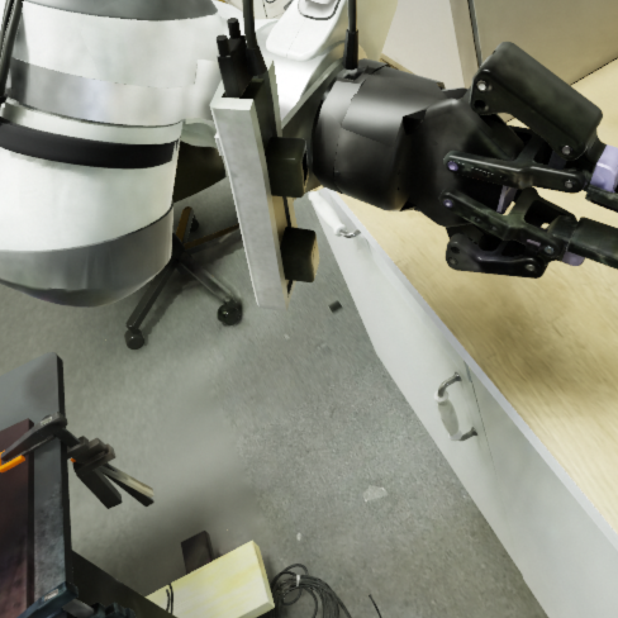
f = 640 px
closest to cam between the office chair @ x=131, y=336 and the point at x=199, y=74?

The point at x=199, y=74.

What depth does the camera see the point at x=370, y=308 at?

Approximately 123.2 centimeters.

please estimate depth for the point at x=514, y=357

Approximately 53.3 centimeters.

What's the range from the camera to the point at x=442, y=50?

Approximately 68.5 centimeters.

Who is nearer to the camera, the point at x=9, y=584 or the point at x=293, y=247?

The point at x=293, y=247.

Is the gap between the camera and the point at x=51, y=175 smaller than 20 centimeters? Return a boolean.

False

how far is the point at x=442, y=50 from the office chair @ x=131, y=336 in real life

Approximately 156.4 centimeters.

